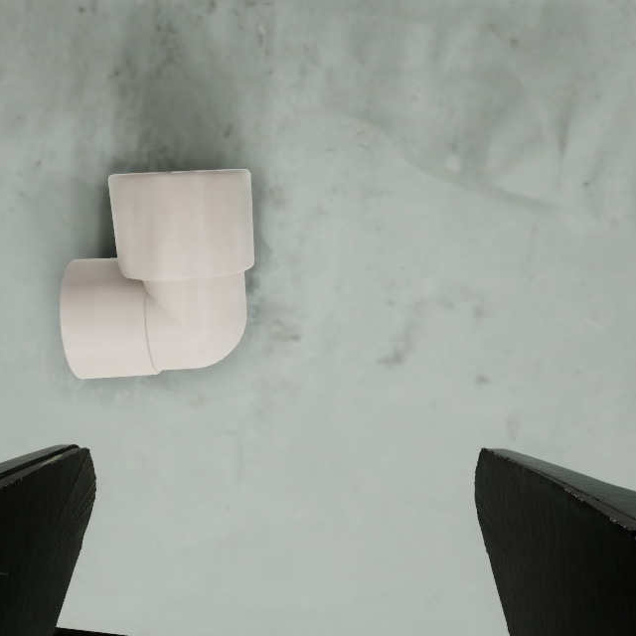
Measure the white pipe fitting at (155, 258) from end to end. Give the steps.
True size ≈ 5.2 cm
Edges: (152, 171), (160, 371)
Size in pixels = √((160 - 152)² + (371 - 171)²) = 200 px
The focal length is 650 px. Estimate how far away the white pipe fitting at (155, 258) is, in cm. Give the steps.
Distance = focal length · true size / size in pixels = 650 · 5.2 / 200 = 16.9 cm
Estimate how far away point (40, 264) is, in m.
0.19
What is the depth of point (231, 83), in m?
0.19
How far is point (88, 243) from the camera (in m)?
0.19
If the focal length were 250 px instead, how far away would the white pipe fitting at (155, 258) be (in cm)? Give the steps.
Distance = focal length · true size / size in pixels = 250 · 5.2 / 200 = 6.5 cm
